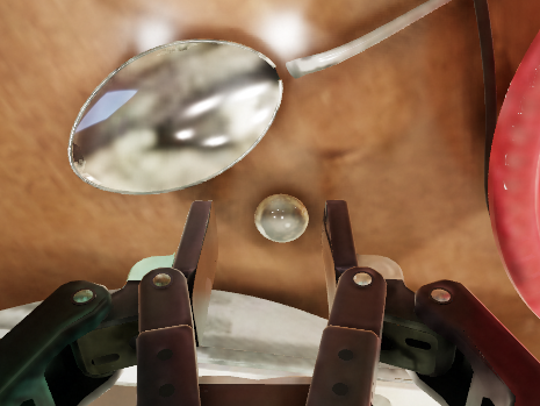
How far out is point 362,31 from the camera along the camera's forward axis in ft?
0.582

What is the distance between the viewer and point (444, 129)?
0.632 ft

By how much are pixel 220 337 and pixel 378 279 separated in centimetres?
7.9

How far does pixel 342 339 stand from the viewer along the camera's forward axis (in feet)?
0.412

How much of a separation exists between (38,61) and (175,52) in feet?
0.147

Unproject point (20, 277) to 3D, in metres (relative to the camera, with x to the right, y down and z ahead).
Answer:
(-0.094, 0.028, 0.232)

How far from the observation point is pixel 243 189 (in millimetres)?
207

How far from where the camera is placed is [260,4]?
0.175m

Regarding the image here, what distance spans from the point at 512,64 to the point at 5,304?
0.668 ft

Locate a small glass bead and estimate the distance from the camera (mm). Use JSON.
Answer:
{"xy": [279, 214], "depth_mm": 203}

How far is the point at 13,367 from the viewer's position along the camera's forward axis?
12.8 centimetres

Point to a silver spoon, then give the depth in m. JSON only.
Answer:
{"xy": [191, 132], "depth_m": 0.191}

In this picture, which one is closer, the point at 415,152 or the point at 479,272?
the point at 415,152

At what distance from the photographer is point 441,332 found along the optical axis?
13.7 centimetres

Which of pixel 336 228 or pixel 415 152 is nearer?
pixel 336 228

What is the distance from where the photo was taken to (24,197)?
0.698 ft

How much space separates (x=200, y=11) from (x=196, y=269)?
7.6 cm

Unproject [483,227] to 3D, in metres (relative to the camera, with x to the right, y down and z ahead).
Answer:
(0.076, 0.009, 0.212)

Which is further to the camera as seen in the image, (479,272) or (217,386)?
(479,272)
